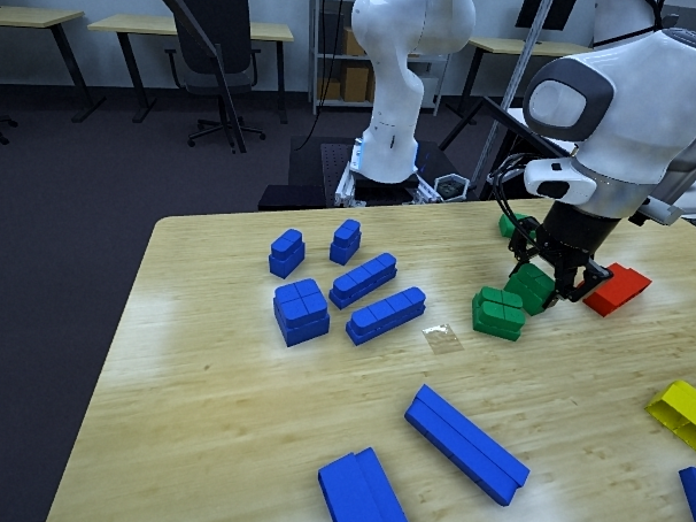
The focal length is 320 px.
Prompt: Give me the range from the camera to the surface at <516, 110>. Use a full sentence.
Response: The picture puts the surface at <516, 110> at a depth of 161.4 centimetres.

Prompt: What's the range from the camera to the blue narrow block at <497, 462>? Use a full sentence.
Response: From the lens, the blue narrow block at <497, 462> is about 33.9 centimetres away.

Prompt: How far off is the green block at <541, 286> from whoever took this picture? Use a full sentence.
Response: The green block at <541, 286> has a depth from the camera of 50.2 centimetres.

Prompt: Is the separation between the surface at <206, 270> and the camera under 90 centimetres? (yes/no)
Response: yes

